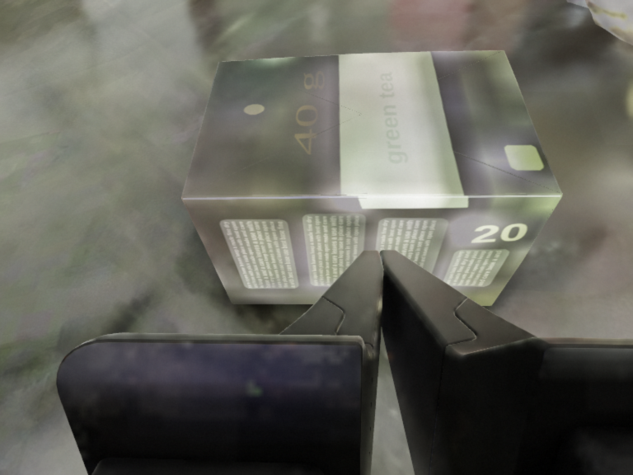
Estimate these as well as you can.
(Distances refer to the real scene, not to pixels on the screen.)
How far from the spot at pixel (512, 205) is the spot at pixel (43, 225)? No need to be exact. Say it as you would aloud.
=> twenty-six centimetres
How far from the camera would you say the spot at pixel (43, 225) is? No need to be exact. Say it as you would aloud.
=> twenty-six centimetres
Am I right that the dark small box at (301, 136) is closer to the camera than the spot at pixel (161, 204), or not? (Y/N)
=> Y
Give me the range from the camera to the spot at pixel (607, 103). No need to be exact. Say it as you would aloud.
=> thirty centimetres
